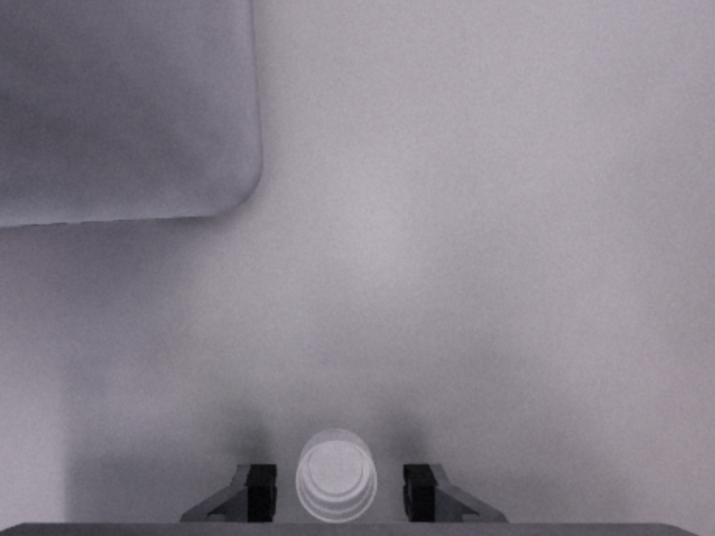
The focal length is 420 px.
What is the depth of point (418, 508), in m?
0.15
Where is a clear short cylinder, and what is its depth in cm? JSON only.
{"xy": [332, 490], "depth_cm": 17.6}
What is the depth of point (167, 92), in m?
0.07
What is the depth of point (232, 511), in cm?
14.2
